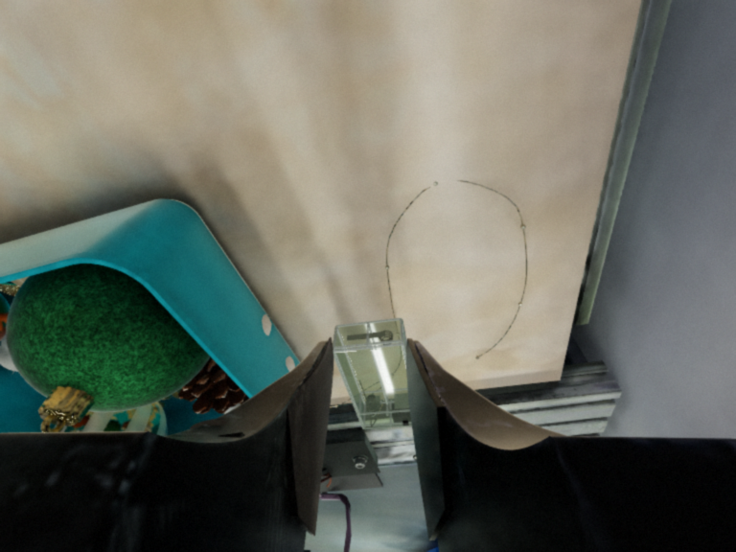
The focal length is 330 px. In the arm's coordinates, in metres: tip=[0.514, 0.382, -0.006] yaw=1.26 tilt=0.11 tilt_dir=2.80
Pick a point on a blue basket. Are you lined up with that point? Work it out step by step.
Blue basket: at (117, 238)
Where the gripper would land: (368, 260)
Gap right in the picture ≈ -0.090 m
Gap up in the picture ≈ 0.045 m
Picture right, in the arm's axes = (cos(yaw), sin(yaw)) = (cos(1.26), sin(1.26)) = (0.306, 0.952)
Picture up, in the arm's axes = (-sin(yaw), cos(yaw)) = (-0.952, 0.306)
Move = gap right × picture right + gap up × picture up = -0.090 × (0.306, 0.952) + 0.045 × (-0.952, 0.306) = (-0.070, -0.072) m
New position = tip + move = (0.514, 0.382) + (-0.070, -0.072) = (0.444, 0.310) m
Distance to move = √((-0.070)² + (-0.072)²) = 0.100 m
Lined up (within 0.02 m)? 0.100 ≥ 0.02, so no
